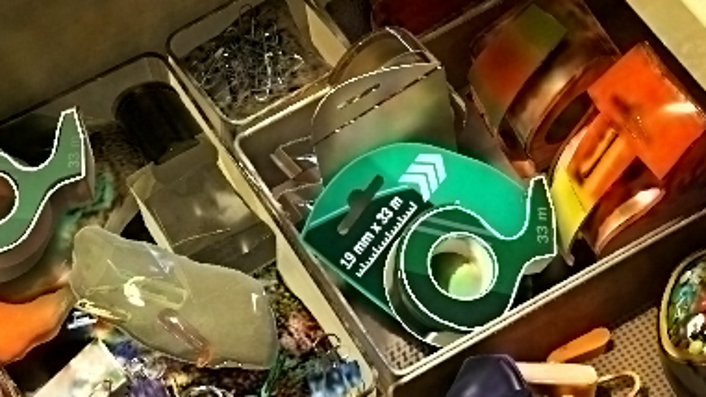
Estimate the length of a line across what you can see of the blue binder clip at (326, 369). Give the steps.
Physical span ≈ 2.4 cm
Opposite edges: (307, 376), (357, 360)
Span in the image = √((357 − 307)² + (376 − 360)²) = 52 px
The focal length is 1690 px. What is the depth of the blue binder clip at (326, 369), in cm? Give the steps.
Distance = focal length × physical span / span in the image = 1690 × 2.4 / 52 = 78.0 cm
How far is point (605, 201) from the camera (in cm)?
77.0
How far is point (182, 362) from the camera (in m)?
0.794
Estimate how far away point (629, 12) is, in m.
0.874
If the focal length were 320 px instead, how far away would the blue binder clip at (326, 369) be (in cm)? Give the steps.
Distance = focal length × physical span / span in the image = 320 × 2.4 / 52 = 14.8 cm
